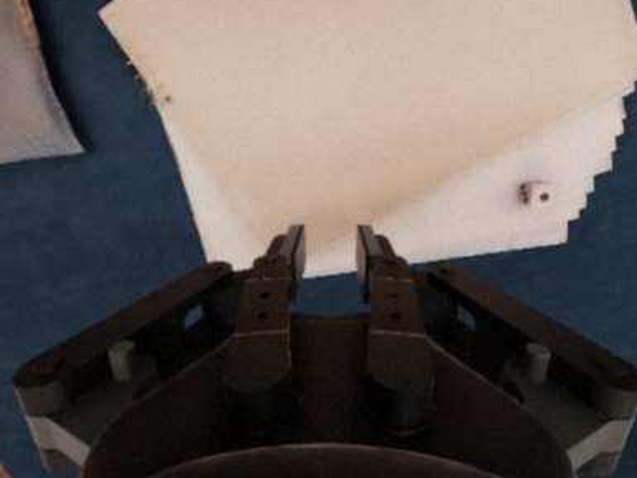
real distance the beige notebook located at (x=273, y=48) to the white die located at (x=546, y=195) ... 21 centimeters.
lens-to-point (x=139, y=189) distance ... 25 centimeters.
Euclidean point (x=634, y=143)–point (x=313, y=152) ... 23 centimeters.
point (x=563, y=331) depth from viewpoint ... 8 centimeters.
